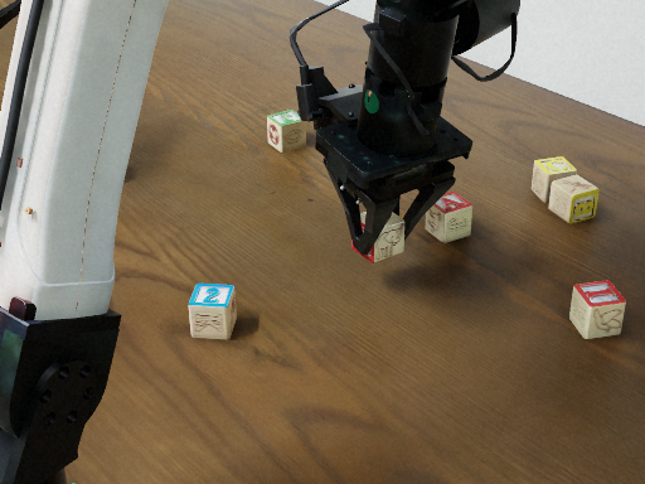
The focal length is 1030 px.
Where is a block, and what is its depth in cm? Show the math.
Location: (289, 121)
Edges: (286, 110), (286, 150)
Size in the image = 150 - 110 = 40 px
Actual size ≈ 4.2 cm
Distance = focal length * actual size / size in the image = 1030 * 4.2 / 40 = 108.2 cm
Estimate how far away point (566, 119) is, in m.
1.101
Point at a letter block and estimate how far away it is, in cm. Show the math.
Location: (454, 207)
Edges: (425, 217), (472, 217)
Size in the image = 472 - 425 = 47 px
Actual size ≈ 4.0 cm
Distance = focal length * actual size / size in the image = 1030 * 4.0 / 47 = 87.7 cm
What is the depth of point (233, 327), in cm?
78.2
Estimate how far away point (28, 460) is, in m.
0.480
